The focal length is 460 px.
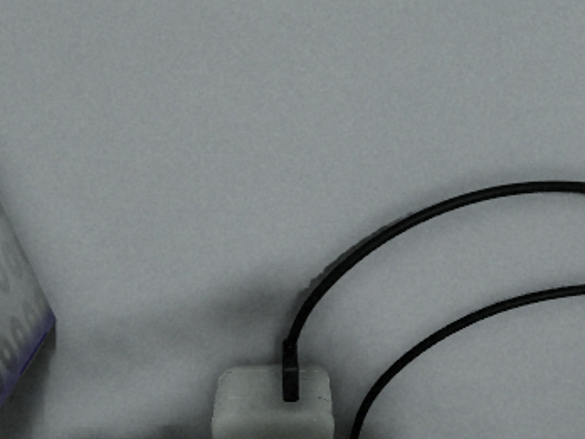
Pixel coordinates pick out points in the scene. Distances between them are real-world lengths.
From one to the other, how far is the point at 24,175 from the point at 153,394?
0.341 ft

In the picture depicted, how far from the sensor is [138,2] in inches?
4.90

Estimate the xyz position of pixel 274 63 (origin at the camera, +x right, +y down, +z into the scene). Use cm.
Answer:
(-0.5, -4.6, 13.3)

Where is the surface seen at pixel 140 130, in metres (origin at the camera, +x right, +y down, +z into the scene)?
(-0.047, -0.028, 0.142)

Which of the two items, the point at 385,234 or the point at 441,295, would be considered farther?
the point at 441,295

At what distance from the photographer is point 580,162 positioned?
0.492ft

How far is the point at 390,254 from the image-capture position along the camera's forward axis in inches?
6.53

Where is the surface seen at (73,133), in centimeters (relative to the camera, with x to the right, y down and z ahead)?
(-6.8, -2.7, 14.2)

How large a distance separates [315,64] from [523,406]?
0.567 feet

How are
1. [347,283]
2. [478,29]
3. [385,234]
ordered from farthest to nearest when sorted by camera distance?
[347,283] → [385,234] → [478,29]

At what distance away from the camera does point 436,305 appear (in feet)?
0.581

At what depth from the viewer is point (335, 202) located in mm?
155

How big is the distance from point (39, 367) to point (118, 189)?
90 millimetres

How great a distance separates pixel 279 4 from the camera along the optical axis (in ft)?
0.412

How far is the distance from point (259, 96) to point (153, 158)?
40 mm

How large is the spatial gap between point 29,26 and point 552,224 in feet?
0.582

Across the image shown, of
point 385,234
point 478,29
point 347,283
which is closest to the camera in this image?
point 478,29

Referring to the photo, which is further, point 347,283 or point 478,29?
point 347,283

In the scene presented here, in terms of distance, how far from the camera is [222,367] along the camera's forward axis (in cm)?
19.0

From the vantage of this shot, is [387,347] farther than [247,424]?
Yes

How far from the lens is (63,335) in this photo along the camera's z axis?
18.1 cm

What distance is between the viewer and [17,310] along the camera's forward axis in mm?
154

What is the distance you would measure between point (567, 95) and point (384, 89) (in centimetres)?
5.6
